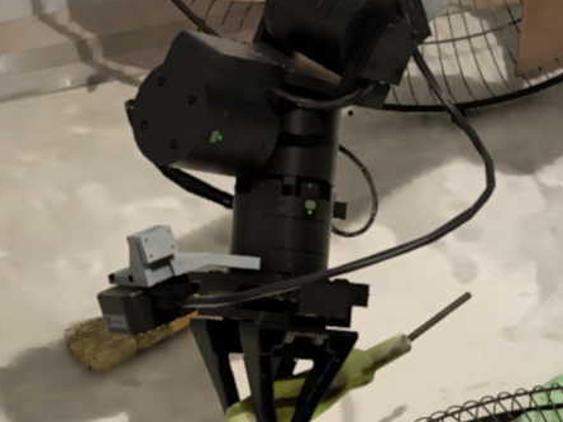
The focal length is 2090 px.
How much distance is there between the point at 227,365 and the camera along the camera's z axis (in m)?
1.188

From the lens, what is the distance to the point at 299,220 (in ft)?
3.814

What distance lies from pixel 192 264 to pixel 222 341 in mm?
72

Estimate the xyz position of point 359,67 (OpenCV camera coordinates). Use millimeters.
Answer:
(43, -79, 1141)

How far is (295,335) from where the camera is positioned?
3.771ft

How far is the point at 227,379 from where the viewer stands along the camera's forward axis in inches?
46.75

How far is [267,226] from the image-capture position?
116.2 centimetres

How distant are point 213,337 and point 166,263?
0.073 meters

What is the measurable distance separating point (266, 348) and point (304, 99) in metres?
0.139

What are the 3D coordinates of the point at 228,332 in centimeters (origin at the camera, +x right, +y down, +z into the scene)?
(-3.0, 6.9, 119.1)

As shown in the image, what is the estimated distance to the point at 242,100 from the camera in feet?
3.687

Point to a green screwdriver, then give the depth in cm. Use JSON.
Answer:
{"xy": [383, 353], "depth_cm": 121.6}

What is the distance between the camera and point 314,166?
116.7 cm

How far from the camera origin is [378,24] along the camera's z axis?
113.9cm
